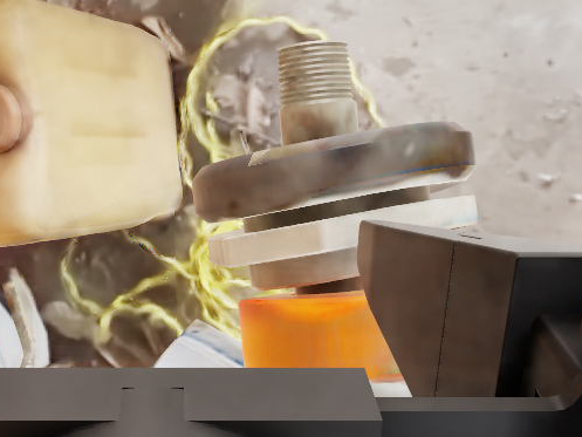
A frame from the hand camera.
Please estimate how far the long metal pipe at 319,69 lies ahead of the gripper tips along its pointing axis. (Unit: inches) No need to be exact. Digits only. 2
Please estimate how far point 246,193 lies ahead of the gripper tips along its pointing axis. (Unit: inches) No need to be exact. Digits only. 1
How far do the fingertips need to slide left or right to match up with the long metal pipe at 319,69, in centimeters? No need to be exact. 4 right
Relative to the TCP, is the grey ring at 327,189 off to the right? yes
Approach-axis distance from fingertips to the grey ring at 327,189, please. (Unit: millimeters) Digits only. 19
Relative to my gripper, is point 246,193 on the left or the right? right
